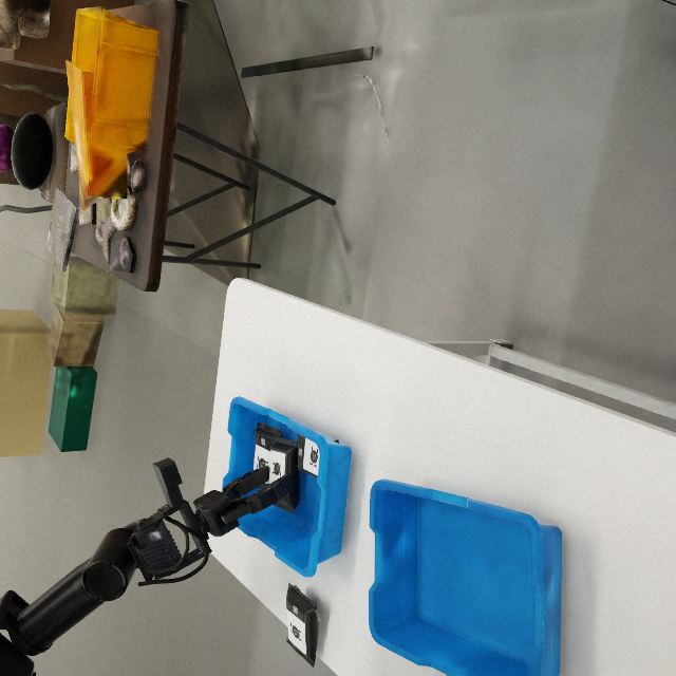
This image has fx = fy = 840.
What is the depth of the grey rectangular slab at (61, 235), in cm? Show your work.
Physical size ~ 22.4 cm
Edges: (58, 263), (67, 195)
Size in pixels = sqrt((67 - 58)**2 + (263 - 195)**2) = 69 px
Distance = focal length * physical size / size in pixels = 840 * 22.4 / 69 = 272.7 cm
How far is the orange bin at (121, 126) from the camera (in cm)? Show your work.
Physical size ~ 45.5 cm
Edges: (95, 202), (116, 15)
Size in pixels = sqrt((116 - 95)**2 + (202 - 15)**2) = 188 px
Distance = focal length * physical size / size in pixels = 840 * 45.5 / 188 = 203.3 cm
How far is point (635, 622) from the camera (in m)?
0.961
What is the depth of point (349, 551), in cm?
140.9
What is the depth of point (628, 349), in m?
1.834
